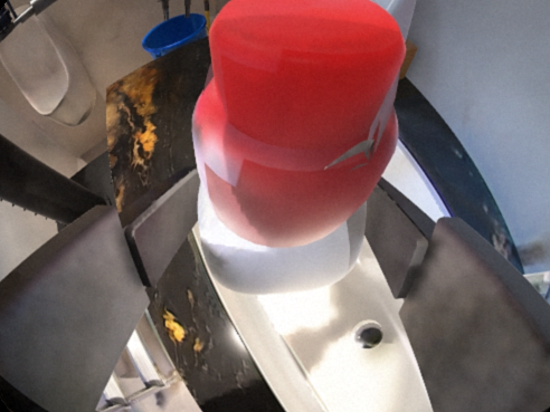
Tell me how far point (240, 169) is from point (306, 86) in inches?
0.59

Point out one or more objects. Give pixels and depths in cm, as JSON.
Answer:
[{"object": "white bottle", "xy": [229, 255], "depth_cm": 6.4}, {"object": "red bottle cap", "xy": [301, 82], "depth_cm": 1.9}]

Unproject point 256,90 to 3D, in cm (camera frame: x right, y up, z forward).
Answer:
(-0.2, 1.1, 2.1)

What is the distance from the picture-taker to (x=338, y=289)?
1.300 feet

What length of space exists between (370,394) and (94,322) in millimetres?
508

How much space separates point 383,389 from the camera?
33.1cm

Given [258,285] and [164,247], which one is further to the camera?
[258,285]

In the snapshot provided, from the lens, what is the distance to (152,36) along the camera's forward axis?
2.267 ft

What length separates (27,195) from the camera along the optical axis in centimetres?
39.7

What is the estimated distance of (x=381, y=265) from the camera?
6.1cm

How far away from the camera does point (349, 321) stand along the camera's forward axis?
38.0cm

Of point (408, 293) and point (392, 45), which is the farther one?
point (408, 293)

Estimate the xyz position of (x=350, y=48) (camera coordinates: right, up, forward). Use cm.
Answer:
(0.7, 1.4, 1.7)

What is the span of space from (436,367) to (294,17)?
0.061m

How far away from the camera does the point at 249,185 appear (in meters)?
0.032

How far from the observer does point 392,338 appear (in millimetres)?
362

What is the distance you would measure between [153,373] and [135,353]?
0.400ft
